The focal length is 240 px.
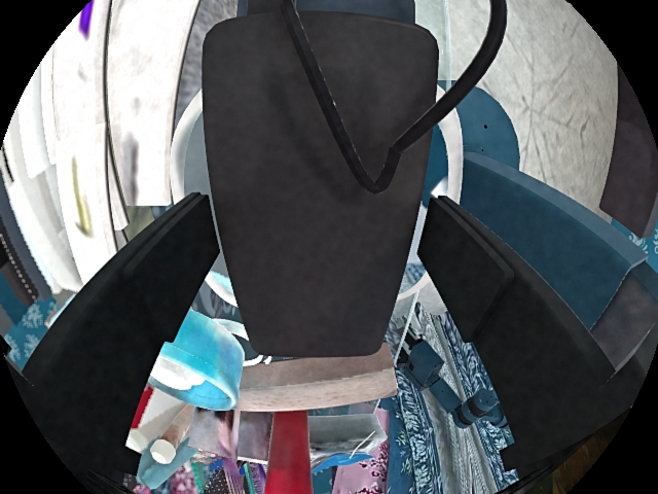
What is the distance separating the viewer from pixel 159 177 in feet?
0.32

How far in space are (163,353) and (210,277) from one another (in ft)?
0.19

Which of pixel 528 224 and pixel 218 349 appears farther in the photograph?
pixel 528 224

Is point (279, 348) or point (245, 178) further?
point (279, 348)

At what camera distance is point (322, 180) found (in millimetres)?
63

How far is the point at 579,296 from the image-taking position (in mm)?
180

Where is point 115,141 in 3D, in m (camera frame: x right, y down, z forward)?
(-0.117, -0.058, 0.082)

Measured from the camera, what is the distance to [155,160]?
0.09m

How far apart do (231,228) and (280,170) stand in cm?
2.4

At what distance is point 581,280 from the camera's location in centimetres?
17.9

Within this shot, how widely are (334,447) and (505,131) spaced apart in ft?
2.91

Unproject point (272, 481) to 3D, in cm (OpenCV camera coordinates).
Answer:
(-6.3, 26.3, 16.7)

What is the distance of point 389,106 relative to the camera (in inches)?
2.06

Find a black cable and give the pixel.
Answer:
(341, 132)

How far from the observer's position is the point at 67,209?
0.251 feet

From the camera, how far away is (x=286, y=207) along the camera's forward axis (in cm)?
6.7

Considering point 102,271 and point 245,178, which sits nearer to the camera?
point 102,271

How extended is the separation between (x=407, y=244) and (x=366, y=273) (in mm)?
17
